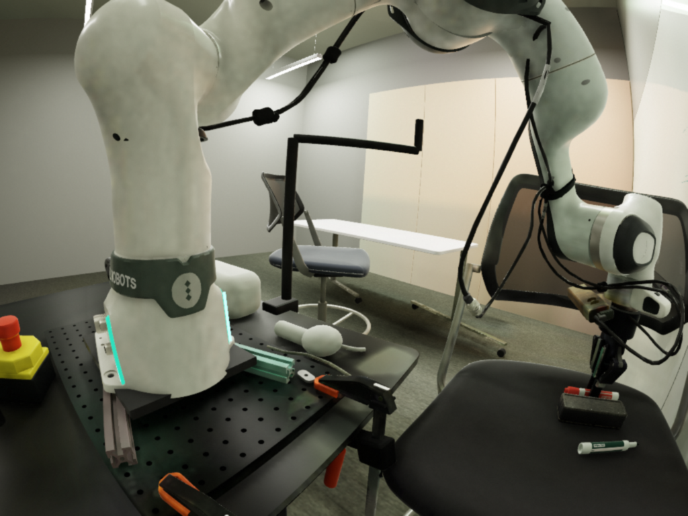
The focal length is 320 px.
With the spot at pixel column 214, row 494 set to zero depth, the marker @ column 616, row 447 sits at 0.085 m.
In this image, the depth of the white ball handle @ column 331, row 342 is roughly 0.454 m.
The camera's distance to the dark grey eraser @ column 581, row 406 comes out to 0.378 m.
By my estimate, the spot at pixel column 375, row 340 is 0.539 m from the camera.
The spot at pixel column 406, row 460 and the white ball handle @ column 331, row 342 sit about 0.198 m from each other.
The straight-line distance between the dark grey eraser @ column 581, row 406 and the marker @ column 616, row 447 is 0.100 m.
